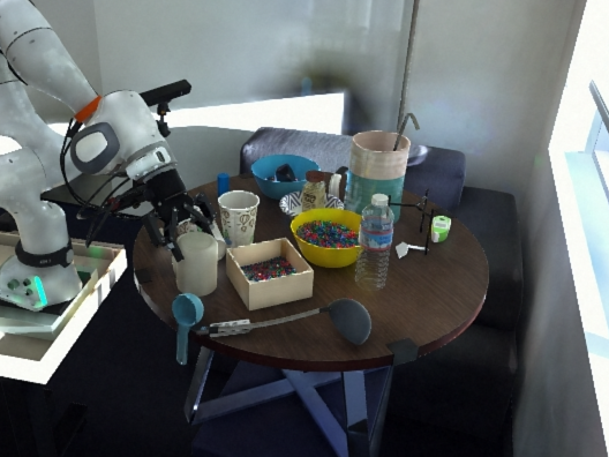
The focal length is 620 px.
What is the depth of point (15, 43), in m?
1.208
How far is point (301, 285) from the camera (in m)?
1.192
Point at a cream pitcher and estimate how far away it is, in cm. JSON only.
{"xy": [201, 252], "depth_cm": 115.5}
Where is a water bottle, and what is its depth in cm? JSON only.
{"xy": [376, 241], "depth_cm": 117.1}
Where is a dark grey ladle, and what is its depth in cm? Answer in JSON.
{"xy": [351, 315], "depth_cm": 106.0}
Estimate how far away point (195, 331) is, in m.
1.113
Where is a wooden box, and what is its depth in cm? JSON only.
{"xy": [264, 252], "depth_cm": 128.8}
